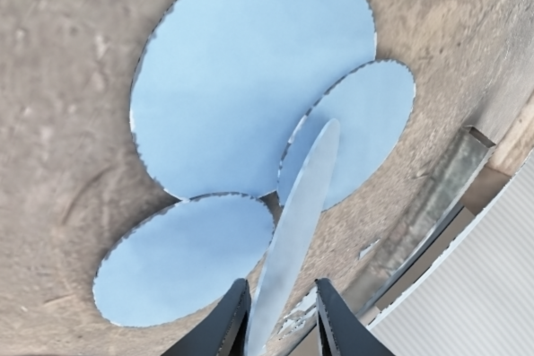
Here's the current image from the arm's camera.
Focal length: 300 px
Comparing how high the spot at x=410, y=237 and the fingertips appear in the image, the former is higher.
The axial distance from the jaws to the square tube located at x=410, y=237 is 9.3 inches.
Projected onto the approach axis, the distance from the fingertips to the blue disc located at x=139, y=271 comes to 0.4 inches.
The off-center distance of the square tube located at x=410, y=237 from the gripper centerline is 6.8 inches to the right.
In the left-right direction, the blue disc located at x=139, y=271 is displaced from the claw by 2.8 inches to the left.
